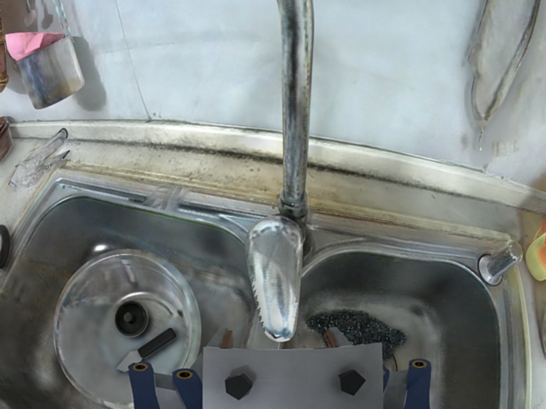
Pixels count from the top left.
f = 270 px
Is the metal utensil holder seen at column 52, row 68 at a distance of less than 200 mm from the tips of the gripper fingers? Yes or no? no
The long hanging strip seen at column 492, row 82, relative to the gripper: left side or right side? right
Compute the distance along the gripper's forward axis from the finger tips to the spot at pixel column 43, row 248. 196 mm
The tap lever seen at column 271, row 244 closer than 60 mm to the fingertips? Yes or no? no
As viewed from the wrist camera, by how much is the long hanging strip seen at column 492, row 82 above or below the gripper's line? up by 224 mm
Relative move from jaws to the spot at pixel column 505, row 121? right by 308 mm, up by 200 mm, forward by 94 mm
Is it a move to the right to line the TCP up with the spot at pixel column 43, row 248? Yes or no? no
For pointing straight at the spot at pixel column 143, row 94, is the needed shift up or down in the camera frame? up
